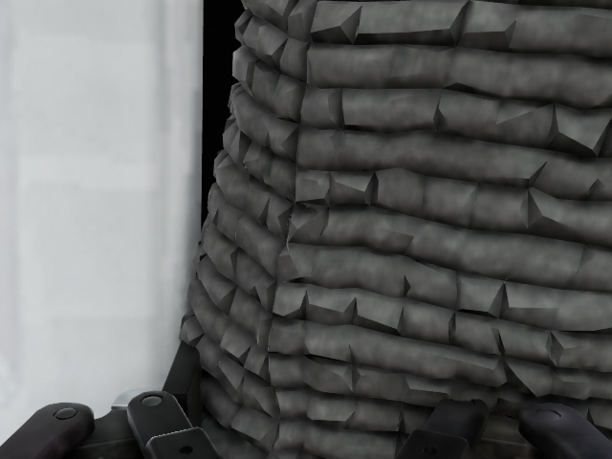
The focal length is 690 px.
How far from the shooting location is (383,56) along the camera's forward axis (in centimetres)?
15.0

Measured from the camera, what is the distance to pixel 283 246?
171 millimetres

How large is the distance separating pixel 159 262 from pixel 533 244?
108mm

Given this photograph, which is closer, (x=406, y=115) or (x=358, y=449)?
(x=406, y=115)

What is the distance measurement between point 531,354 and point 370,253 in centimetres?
4.3

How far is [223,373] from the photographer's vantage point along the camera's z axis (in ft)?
0.61

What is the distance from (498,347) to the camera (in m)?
0.16

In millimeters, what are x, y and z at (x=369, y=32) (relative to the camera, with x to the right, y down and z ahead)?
(14, -43, 150)

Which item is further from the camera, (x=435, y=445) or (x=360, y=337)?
(x=360, y=337)

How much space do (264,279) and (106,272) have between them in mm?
55

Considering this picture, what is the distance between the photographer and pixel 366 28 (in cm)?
15.1

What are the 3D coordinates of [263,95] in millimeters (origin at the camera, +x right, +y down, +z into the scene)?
(-10, -33, 169)

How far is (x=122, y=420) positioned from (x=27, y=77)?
9.4cm

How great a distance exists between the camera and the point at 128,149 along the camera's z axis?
197 millimetres

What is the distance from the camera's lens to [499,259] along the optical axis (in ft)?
0.52

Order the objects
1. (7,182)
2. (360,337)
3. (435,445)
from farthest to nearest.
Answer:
(7,182), (360,337), (435,445)

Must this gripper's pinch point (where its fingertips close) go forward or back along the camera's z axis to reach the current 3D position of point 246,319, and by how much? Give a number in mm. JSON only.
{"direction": "back", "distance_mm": 34}

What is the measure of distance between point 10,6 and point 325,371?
0.408 ft

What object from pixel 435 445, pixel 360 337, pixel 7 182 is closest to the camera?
pixel 435 445

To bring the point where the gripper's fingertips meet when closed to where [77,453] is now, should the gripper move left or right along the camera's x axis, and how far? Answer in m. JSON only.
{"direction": "left", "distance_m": 0.050}

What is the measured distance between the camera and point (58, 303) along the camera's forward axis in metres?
0.20

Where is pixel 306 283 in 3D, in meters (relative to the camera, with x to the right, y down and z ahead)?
(0.000, 0.013, 0.167)

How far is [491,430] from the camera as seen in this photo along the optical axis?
6.35 inches

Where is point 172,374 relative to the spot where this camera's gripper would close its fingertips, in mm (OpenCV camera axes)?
(-35, -3, -32)

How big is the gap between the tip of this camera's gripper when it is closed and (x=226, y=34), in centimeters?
20.5
